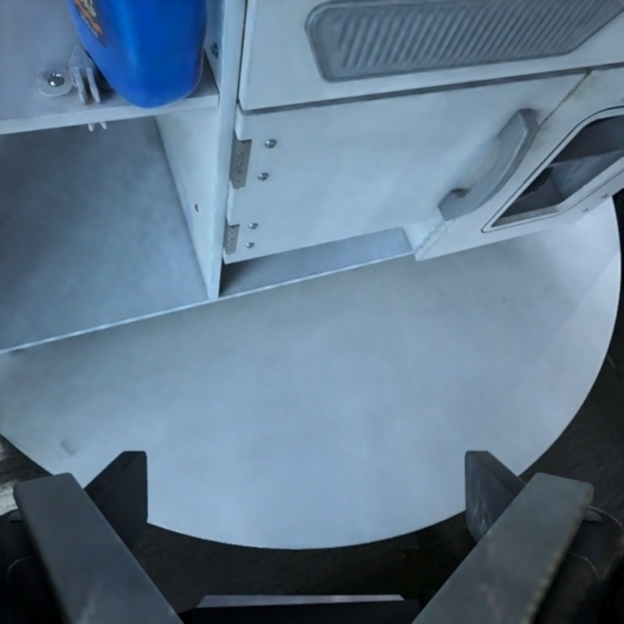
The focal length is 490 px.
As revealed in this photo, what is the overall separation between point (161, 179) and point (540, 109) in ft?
1.27

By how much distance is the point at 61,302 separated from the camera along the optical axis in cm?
48.6

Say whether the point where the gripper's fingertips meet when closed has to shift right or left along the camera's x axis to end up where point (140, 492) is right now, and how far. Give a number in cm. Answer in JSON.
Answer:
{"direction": "left", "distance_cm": 4.3}

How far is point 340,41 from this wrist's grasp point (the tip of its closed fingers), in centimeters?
19.2

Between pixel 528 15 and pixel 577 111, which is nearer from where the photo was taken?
pixel 528 15

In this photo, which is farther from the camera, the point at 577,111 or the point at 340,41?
the point at 577,111

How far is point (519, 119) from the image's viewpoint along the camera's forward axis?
0.34 metres

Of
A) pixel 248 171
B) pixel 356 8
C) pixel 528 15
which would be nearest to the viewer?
pixel 356 8

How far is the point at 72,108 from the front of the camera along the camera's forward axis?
0.23 metres

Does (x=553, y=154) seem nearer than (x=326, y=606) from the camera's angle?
No

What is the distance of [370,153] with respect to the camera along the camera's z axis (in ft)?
1.10

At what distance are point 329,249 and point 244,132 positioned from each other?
0.30 metres

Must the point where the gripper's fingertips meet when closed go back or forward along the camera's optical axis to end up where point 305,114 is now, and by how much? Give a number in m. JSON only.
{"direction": "forward", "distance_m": 0.126}

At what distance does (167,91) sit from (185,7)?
4.0 cm

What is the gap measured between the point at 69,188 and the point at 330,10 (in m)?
0.41

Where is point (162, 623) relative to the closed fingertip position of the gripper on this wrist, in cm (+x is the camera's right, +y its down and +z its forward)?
(-1.4, -1.4, -9.6)

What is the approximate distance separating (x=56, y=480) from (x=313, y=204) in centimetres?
31.2

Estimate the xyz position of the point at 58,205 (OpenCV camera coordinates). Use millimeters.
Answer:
(-267, -112, 519)

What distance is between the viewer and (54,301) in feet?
1.59

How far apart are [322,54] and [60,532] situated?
228 mm

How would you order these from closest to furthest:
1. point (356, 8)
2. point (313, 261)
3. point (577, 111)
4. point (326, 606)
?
1. point (326, 606)
2. point (356, 8)
3. point (577, 111)
4. point (313, 261)

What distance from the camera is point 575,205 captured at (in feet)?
1.97

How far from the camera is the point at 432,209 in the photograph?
1.514ft

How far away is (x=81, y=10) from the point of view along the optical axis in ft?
0.68

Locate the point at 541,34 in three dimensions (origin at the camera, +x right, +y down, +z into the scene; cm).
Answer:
(12.8, -15.5, 27.6)

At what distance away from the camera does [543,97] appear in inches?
13.40

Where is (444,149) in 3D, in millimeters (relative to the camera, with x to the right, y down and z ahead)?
(97, -119, 363)
